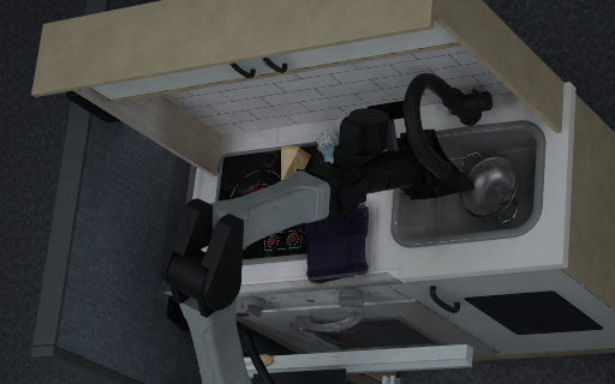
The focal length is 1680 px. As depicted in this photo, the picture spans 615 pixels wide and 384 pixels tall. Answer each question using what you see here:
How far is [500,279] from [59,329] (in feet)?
2.197

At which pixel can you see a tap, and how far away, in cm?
(482,100), 246.2 cm

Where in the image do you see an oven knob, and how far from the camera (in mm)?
(252, 307), 2681 mm

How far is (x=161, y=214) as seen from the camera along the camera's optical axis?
110.79 inches

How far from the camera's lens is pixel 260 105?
2638 millimetres

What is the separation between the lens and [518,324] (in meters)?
2.673

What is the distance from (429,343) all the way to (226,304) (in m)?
0.682

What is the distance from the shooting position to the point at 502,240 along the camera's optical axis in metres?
2.422

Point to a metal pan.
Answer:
(491, 189)

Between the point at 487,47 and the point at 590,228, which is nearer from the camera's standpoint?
the point at 487,47

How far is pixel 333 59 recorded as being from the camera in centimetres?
230.5

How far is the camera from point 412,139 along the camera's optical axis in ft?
7.728

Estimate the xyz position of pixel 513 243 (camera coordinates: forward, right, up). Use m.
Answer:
(2.411, 0.295, -0.073)

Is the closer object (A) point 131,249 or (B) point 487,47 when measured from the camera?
(B) point 487,47

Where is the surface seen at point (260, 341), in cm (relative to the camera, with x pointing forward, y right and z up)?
(303.0, -8.5, -26.9)

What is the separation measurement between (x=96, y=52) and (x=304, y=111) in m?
0.408

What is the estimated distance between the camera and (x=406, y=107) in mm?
2353

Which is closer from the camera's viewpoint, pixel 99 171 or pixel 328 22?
pixel 328 22

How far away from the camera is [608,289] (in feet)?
8.277

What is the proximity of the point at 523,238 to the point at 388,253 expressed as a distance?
0.219 meters
